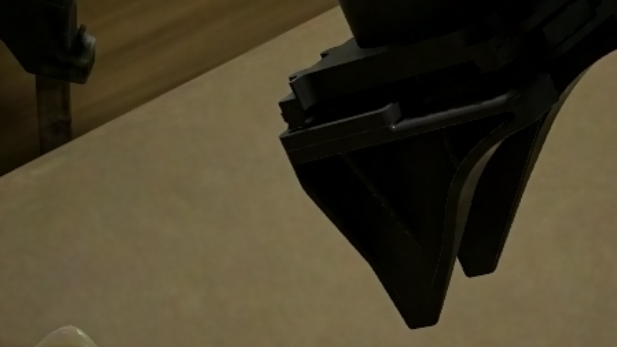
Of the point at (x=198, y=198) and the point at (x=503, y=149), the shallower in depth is the point at (x=503, y=149).
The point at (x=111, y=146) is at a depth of 1.200 m.
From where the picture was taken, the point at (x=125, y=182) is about 1.184 m away.
